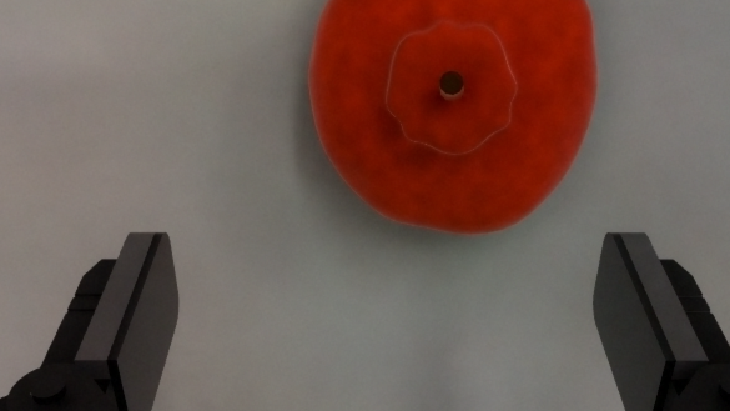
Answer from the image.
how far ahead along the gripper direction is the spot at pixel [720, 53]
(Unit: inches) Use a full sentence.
The along-axis distance from the fingertips to the spot at pixel [720, 53] works out to 4.1 in.
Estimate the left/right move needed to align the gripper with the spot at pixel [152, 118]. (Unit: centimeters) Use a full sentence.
With respect to the gripper tips, the lateral displacement of the spot at pixel [152, 118] is 7.4 cm to the left.
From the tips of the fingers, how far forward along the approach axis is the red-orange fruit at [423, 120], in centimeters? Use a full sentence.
For the fingertips to be even with the red-orange fruit at [423, 120], the arm must advance 3.5 cm.
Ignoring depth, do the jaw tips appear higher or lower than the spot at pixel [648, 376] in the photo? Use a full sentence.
The jaw tips are higher in the photo.
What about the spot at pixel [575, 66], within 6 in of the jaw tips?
yes
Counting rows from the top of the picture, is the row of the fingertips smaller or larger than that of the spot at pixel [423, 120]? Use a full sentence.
The row number is larger for the fingertips.
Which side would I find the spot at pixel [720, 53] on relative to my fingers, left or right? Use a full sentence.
For alignment with the spot at pixel [720, 53], the direction of travel is right.
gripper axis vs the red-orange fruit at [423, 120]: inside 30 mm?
yes
